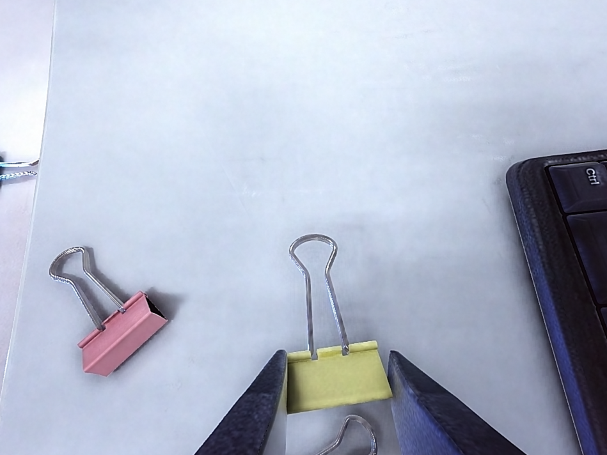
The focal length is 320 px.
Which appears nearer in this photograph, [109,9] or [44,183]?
[44,183]

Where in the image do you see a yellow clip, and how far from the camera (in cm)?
[368, 380], 8.2 cm

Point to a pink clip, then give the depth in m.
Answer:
(138, 317), 0.110 m

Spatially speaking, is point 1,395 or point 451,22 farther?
point 451,22

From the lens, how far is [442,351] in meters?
0.122

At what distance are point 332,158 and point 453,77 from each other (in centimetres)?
7.8

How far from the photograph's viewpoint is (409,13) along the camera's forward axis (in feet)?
0.572

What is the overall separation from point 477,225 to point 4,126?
0.278 m

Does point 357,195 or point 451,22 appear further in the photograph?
point 451,22

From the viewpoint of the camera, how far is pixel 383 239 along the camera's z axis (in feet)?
0.441

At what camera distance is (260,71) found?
157mm

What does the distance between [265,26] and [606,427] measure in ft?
0.694

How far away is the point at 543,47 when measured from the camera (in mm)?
172

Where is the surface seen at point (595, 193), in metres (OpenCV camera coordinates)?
(0.107, -0.013, 0.120)

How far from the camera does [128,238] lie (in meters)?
0.129

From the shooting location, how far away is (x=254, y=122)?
148 mm

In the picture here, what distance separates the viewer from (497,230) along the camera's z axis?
138mm

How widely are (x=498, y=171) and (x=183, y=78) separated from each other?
15.3cm

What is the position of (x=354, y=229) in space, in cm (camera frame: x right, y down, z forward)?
(2.1, 0.1, 13.5)
